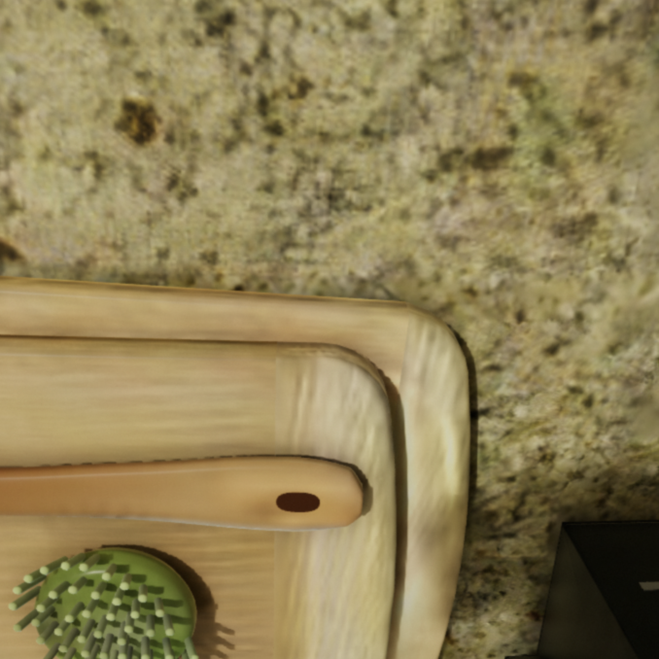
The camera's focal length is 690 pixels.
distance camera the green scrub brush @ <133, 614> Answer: about 27.4cm
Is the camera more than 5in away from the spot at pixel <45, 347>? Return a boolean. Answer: true
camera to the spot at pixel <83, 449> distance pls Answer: about 28.0cm
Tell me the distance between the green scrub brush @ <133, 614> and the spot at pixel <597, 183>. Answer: about 25.3cm
